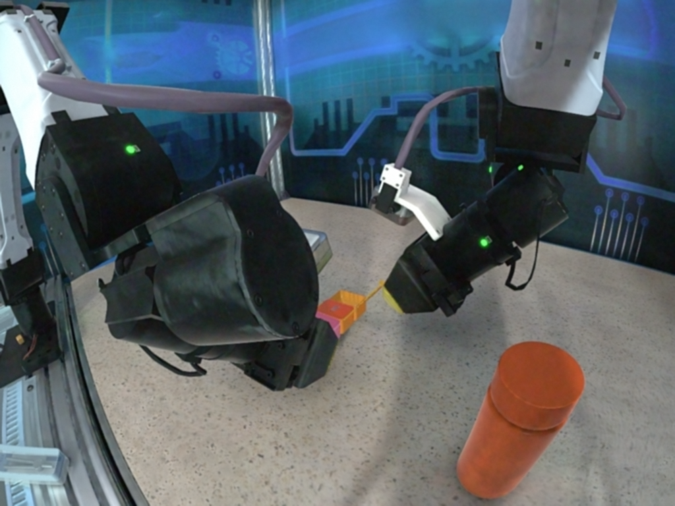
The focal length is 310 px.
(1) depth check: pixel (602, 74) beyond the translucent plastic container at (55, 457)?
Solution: nope
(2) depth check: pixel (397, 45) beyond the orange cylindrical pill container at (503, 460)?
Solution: yep
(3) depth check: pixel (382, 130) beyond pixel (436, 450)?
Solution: yep
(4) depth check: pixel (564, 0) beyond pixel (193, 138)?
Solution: nope
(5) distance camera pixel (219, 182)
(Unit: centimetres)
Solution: It's about 86.2cm away.
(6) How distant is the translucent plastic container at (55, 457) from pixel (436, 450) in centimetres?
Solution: About 32.3cm.
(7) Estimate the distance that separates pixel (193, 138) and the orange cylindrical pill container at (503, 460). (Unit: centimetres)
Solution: 91.3cm
